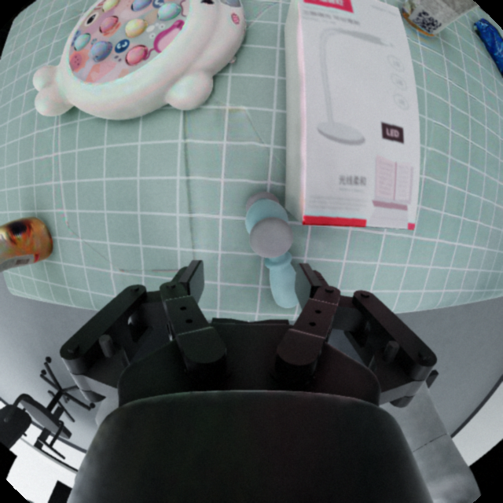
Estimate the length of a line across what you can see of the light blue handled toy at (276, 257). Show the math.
True size ≈ 12.3 cm
Edges: (257, 192), (292, 307)
Apparent size = sqrt((292 - 257)^2 + (307 - 192)^2) = 120 px
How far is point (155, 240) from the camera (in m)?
0.247
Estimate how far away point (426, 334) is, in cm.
114.5
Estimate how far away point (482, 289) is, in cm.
26.9
